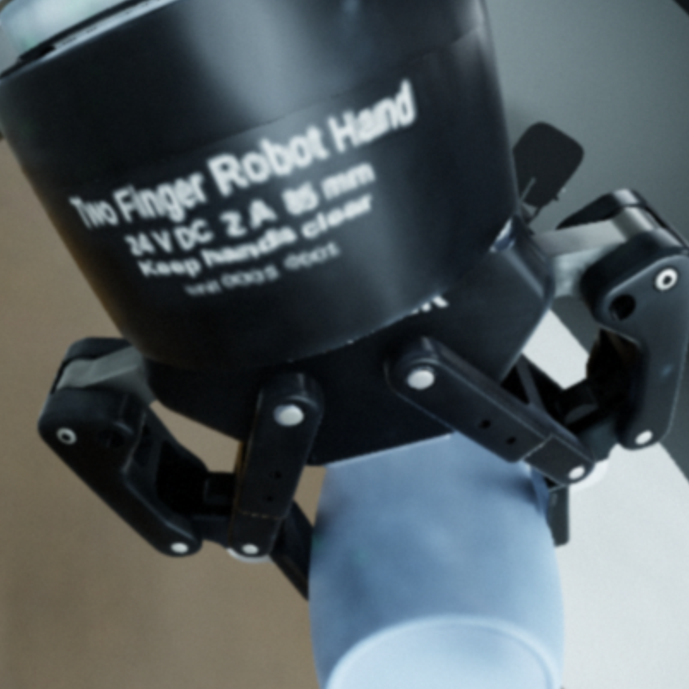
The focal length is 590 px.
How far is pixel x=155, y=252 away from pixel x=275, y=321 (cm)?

I get 1.6 centimeters.

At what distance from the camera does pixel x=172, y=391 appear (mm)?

Close to 113 millimeters.

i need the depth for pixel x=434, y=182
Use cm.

It's 6.7 centimeters away.

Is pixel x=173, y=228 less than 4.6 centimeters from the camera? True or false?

False

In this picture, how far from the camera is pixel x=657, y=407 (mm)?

Approximately 121 millimeters.

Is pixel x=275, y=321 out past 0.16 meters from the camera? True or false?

False

